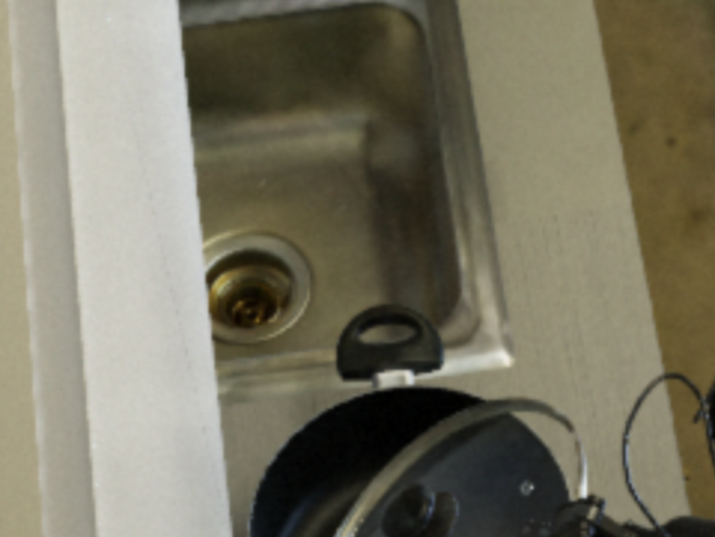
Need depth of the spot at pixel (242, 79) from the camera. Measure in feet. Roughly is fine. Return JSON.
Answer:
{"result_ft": 9}
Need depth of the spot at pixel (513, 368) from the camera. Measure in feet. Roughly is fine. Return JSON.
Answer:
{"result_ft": 8}
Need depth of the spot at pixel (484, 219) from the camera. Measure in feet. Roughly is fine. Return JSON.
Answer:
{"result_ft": 9}
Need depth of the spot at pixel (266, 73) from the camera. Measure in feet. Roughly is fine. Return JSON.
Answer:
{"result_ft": 9}
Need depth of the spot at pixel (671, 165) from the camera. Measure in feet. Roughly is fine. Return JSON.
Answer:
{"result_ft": 13}
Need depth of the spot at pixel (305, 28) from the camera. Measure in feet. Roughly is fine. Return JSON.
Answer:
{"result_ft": 9}
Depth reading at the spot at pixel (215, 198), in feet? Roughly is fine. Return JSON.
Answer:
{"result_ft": 10}
